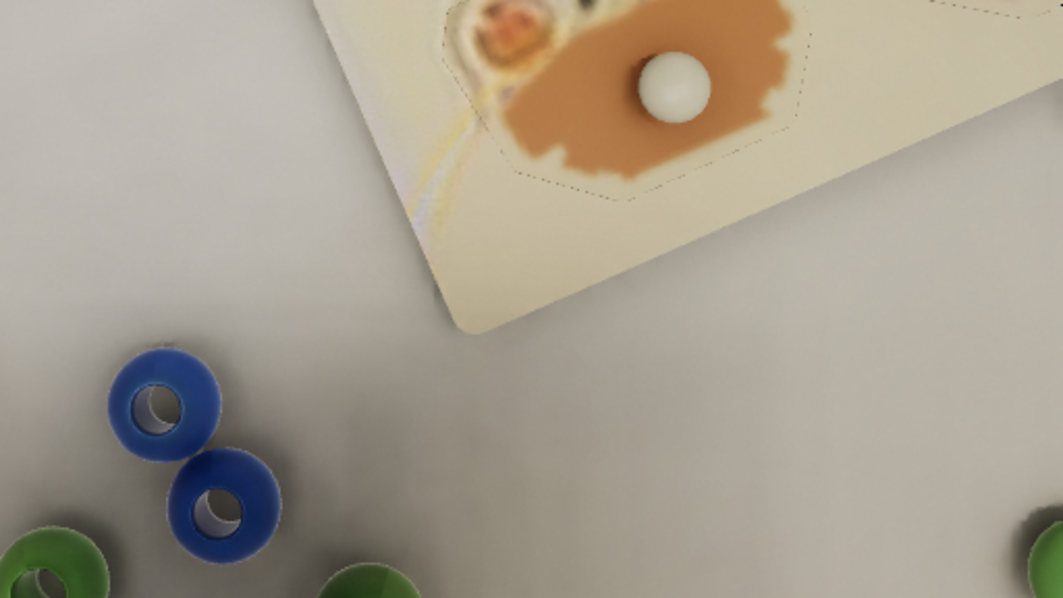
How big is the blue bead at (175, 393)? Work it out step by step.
Actual span ≈ 1.9 cm
Opposite edges: (123, 446), (205, 364)
Span in the image = √((205 - 123)² + (446 - 364)²) = 116 px
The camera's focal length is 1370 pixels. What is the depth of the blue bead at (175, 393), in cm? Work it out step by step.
Distance = focal length × actual span / span in the image = 1370 × 1.9 / 116 = 22.4 cm
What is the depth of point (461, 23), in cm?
23.5
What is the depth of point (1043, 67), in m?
0.233
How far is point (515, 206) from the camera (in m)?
0.233
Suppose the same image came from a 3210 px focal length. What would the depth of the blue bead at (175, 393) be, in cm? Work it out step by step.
Distance = focal length × actual span / span in the image = 3210 × 1.9 / 116 = 52.6 cm
